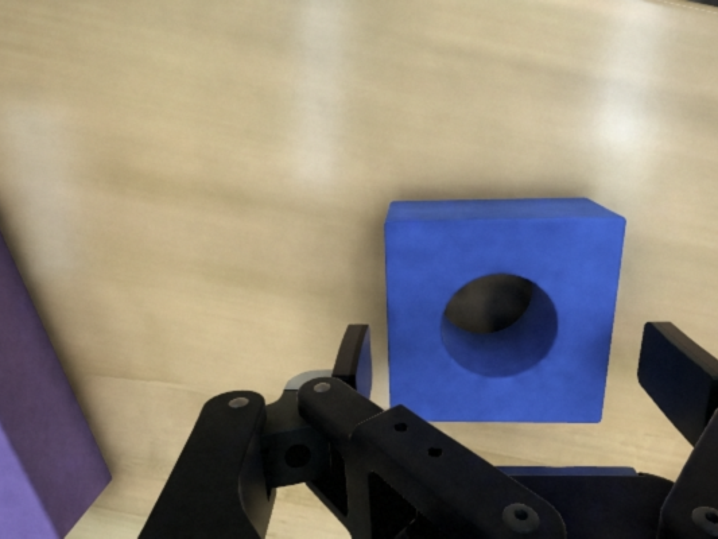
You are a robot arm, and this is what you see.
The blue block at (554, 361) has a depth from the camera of 16.2 cm.
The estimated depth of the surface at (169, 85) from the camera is 18.5 cm.
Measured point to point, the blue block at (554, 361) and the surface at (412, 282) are 5.6 cm apart.
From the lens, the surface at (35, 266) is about 21.4 cm away.
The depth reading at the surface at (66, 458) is 22.1 cm.
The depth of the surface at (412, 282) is 15.9 cm.
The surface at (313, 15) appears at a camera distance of 17.2 cm.
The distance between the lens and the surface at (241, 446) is 9.6 cm.
